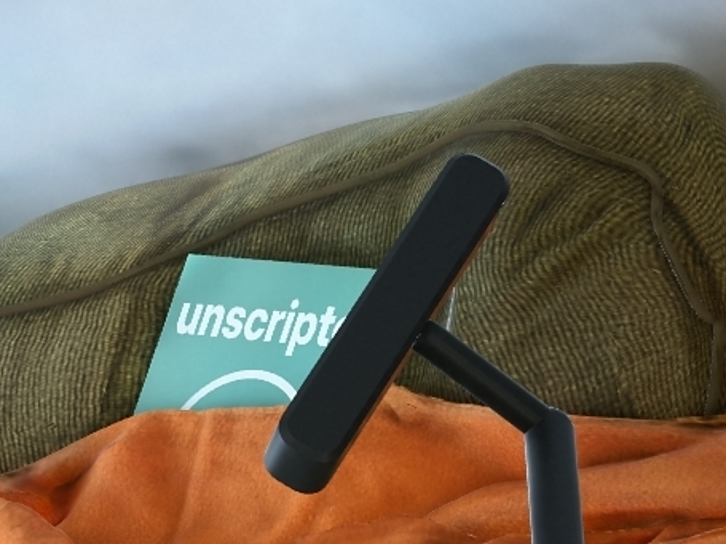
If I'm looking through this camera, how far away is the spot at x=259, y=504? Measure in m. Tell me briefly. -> Approximately 3.32 m.
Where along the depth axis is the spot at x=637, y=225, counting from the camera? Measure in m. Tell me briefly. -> About 3.28 m.
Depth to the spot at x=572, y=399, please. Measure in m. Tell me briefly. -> 3.29 m.
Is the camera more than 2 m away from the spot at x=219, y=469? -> Yes
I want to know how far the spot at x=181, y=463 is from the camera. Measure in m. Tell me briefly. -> Approximately 3.37 m.
